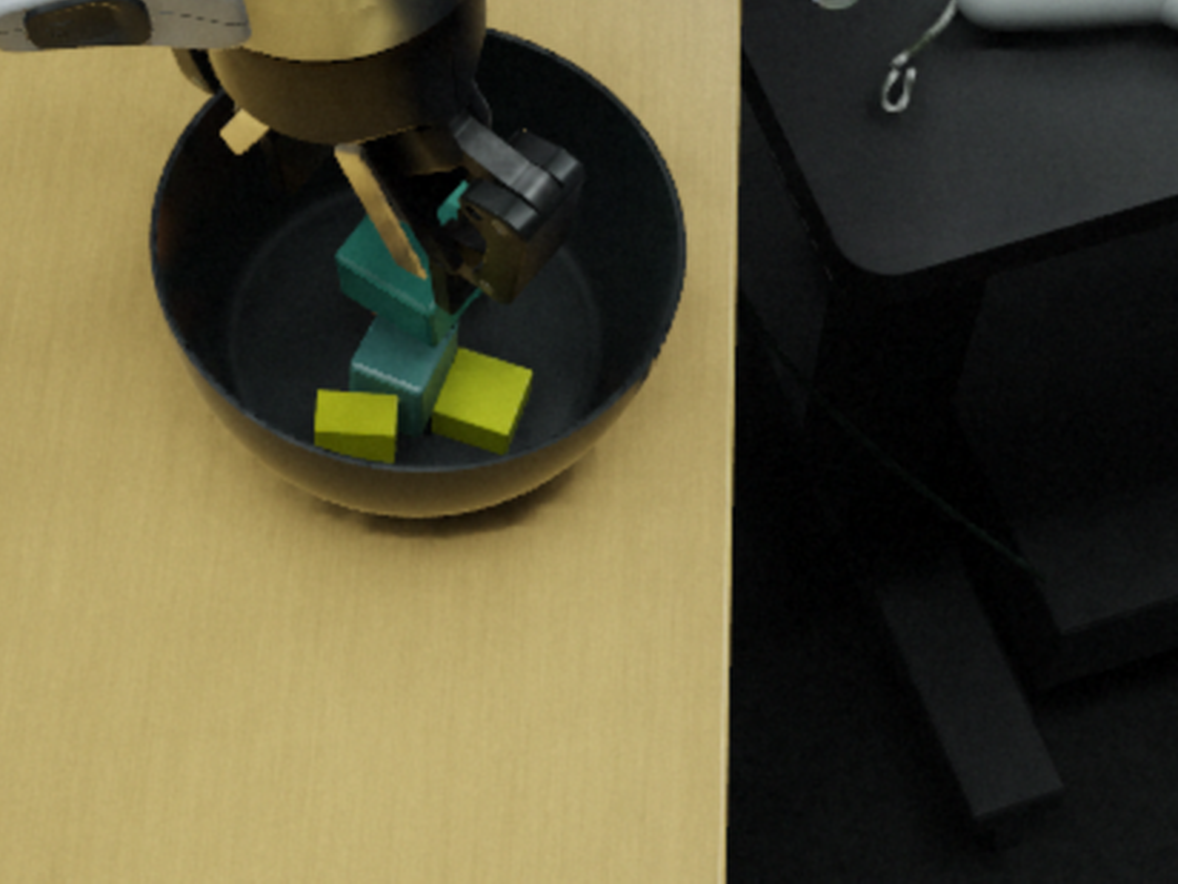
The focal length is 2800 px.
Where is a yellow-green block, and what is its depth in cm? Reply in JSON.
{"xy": [487, 419], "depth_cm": 91.2}
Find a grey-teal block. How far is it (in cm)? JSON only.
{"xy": [390, 350], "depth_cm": 90.4}
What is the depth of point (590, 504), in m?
0.919
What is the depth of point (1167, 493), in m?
1.829
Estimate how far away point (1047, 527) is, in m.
1.818
